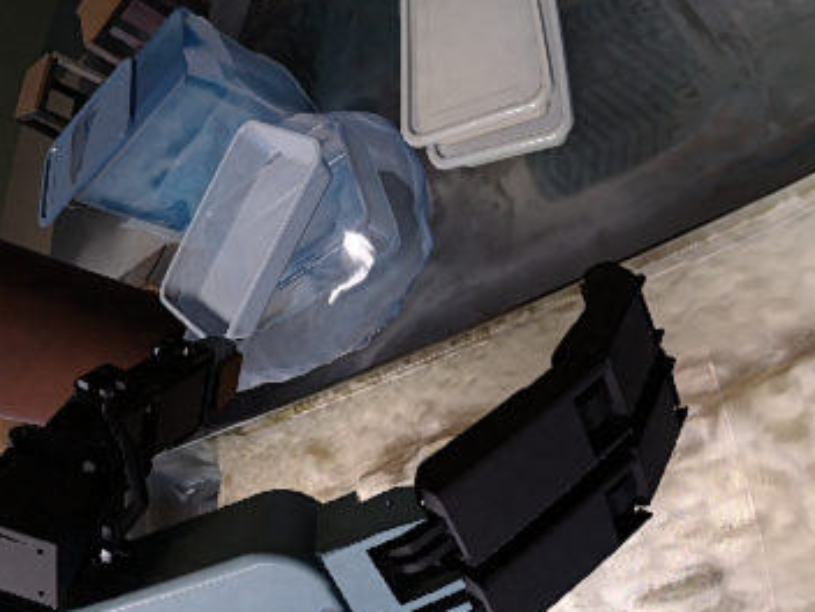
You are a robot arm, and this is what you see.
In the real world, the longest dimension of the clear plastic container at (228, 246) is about 6.0 in.
